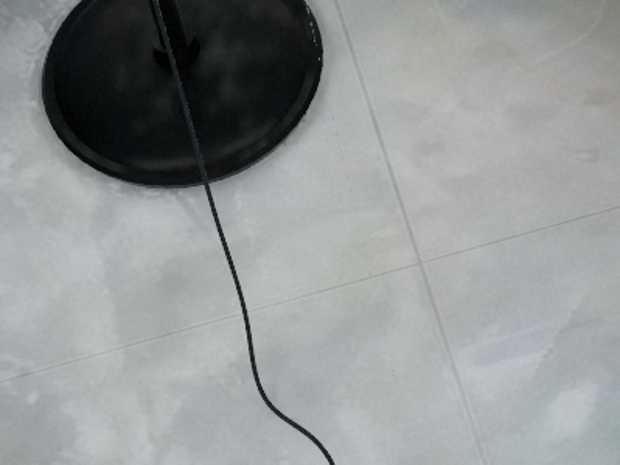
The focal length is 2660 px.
<question>How far does point x=34, y=464 lie from the point of view of this shot in metres? Digits only.</question>
<answer>3.56</answer>
<question>From the camera, how far is point x=306, y=350 in metres? Digits only.</question>
<answer>3.60</answer>
<question>Any idea how far point x=34, y=464 is from point x=466, y=310 in metres? Digits only.</question>
<answer>0.62</answer>
<question>What's the distance from my viewpoint to point x=412, y=143 in metres? Digits only.</question>
<answer>3.76</answer>
<question>How far into the scene is point x=145, y=411, counting from the camera in metres? Digits only.</question>
<answer>3.58</answer>
<question>Camera-to-point x=6, y=139 range in metres? Digits only.</question>
<answer>3.86</answer>
<question>How far apart are point x=306, y=350 and point x=6, y=139 in real space, point to point in metres? Digits only.</question>
<answer>0.59</answer>
<question>Using depth, how far is point x=347, y=257 from point x=145, y=411 in metres? Digits only.</question>
<answer>0.35</answer>
